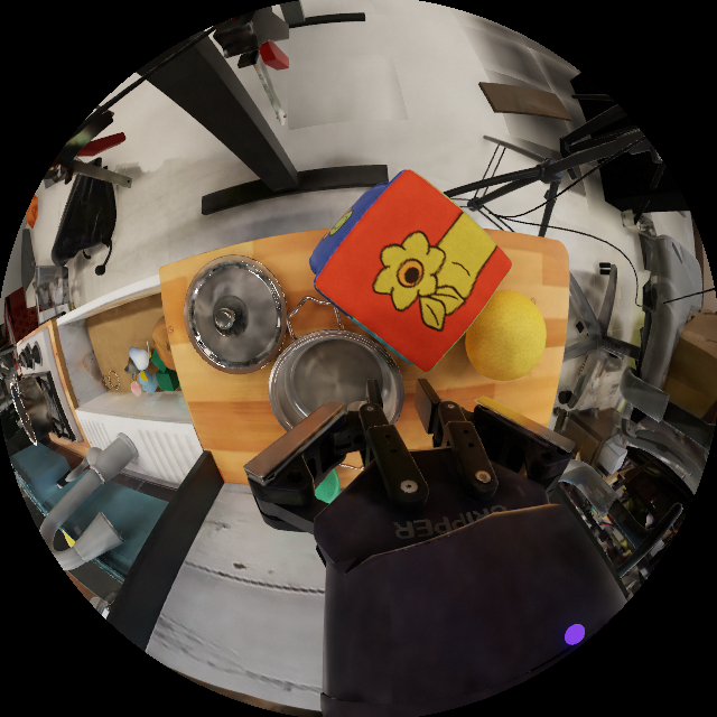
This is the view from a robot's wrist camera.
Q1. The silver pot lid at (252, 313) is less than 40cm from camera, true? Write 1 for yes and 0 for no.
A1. 1

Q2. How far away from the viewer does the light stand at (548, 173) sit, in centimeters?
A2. 27.1cm

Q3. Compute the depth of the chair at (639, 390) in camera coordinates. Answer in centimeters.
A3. 30.2cm

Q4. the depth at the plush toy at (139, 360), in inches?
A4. 10.2in

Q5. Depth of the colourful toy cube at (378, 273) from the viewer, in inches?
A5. 4.2in

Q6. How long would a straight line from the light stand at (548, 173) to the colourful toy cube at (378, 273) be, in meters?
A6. 0.481m

